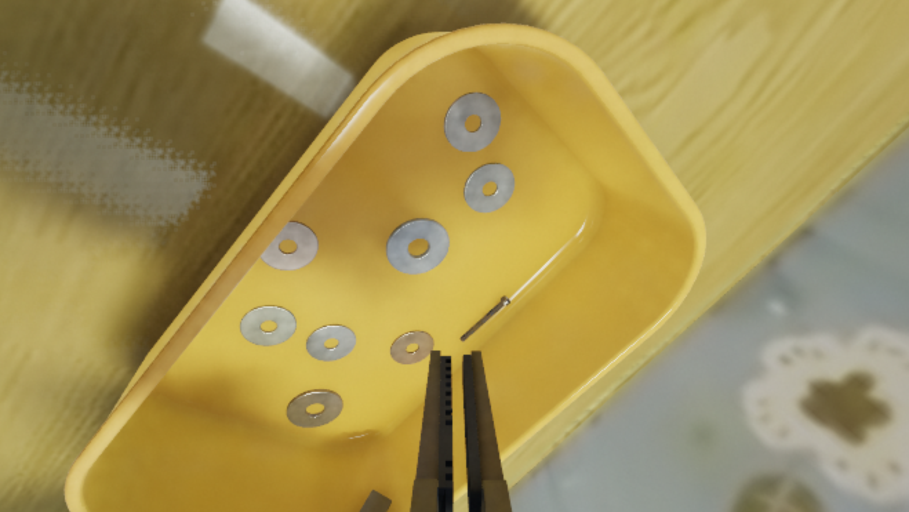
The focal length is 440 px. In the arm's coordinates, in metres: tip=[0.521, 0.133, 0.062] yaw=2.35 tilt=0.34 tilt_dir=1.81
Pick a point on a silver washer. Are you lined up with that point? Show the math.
Silver washer: at (465, 140)
Going straight down, the gripper lands at: (414, 265)
Offset right in the picture ~ 0.024 m
Offset up in the picture ~ 0.059 m
Picture right, in the arm's axes = (cos(yaw), sin(yaw)) = (cos(2.35), sin(2.35)) = (-0.703, 0.711)
Picture up, in the arm's axes = (-sin(yaw), cos(yaw)) = (-0.711, -0.703)
Move = offset right * picture right + offset up * picture up = 0.024 * (-0.703, 0.711) + 0.059 * (-0.711, -0.703) = (-0.059, -0.024) m
Target = tip + move = (0.521, 0.133) + (-0.059, -0.024) = (0.462, 0.109) m
Length of the move = sqrt((-0.059)**2 + (-0.024)**2) = 0.064 m
Lined up (within 0.02 m)? 0.064 >= 0.02, so no
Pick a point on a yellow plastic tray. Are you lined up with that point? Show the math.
Yellow plastic tray: at (231, 487)
Going straight down, the gripper lands at: (414, 265)
Offset right in the picture ~ -0.102 m
Offset up in the picture ~ -0.086 m
Picture right, in the arm's axes = (cos(yaw), sin(yaw)) = (cos(2.35), sin(2.35)) = (-0.703, 0.711)
Picture up, in the arm's axes = (-sin(yaw), cos(yaw)) = (-0.711, -0.703)
Move = offset right * picture right + offset up * picture up = -0.102 * (-0.703, 0.711) + (-0.086) * (-0.711, -0.703) = (0.133, -0.012) m
Target = tip + move = (0.521, 0.133) + (0.133, -0.012) = (0.654, 0.121) m
Length of the move = sqrt(0.133**2 + (-0.012)**2) = 0.134 m
Lined up (within 0.02 m)? 0.134 >= 0.02, so no
